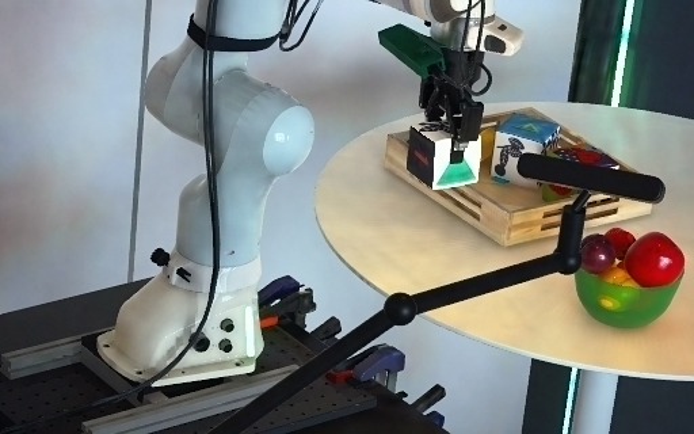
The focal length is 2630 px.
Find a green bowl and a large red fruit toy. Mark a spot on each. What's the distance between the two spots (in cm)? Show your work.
Green bowl: at (629, 308), depth ≈ 356.3 cm
Large red fruit toy: at (666, 262), depth ≈ 354.0 cm
Offset in the image plane ≈ 7.8 cm
Depth offset = 356.3 - 354.0 = 2.3 cm
Distance = √(offset in the image plane² + depth offset²) = √(7.8² + 2.3²) = 8.1 cm
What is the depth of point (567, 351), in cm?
353.8
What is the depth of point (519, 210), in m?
3.800
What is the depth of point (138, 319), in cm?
340.5
